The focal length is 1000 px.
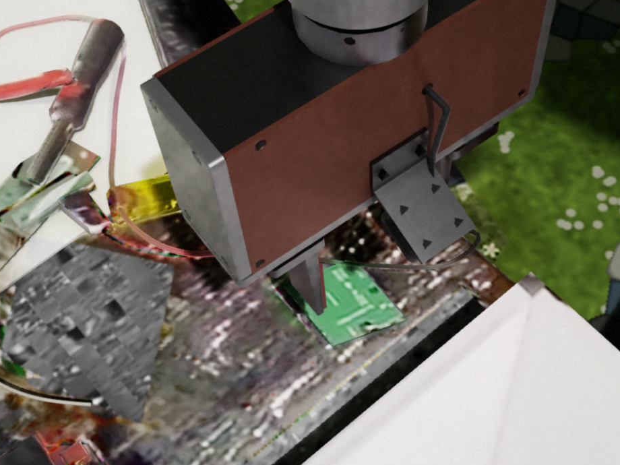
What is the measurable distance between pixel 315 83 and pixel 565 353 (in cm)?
22.6

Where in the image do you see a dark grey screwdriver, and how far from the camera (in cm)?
(85, 84), 61.7 cm

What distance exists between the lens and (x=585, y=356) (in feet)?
1.58

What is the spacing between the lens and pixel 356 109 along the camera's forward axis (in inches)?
13.50

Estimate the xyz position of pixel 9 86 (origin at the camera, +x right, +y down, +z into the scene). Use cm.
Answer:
(-18.5, -9.0, 62.1)

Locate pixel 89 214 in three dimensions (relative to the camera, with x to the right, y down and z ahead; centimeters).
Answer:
(-12.7, -1.0, 58.2)

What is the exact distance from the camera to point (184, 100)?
12.95 inches

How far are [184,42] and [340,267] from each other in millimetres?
181

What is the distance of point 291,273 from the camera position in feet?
1.54

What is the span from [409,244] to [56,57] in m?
0.36

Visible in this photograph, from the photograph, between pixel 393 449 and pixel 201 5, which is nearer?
pixel 393 449

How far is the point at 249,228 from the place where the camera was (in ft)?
1.17

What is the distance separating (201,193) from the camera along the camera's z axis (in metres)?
0.35

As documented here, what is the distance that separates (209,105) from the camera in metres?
0.33

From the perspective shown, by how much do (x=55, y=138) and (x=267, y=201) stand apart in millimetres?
292

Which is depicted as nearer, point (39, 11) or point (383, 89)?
point (383, 89)

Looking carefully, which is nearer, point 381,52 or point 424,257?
point 381,52

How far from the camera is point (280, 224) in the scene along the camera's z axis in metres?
0.37
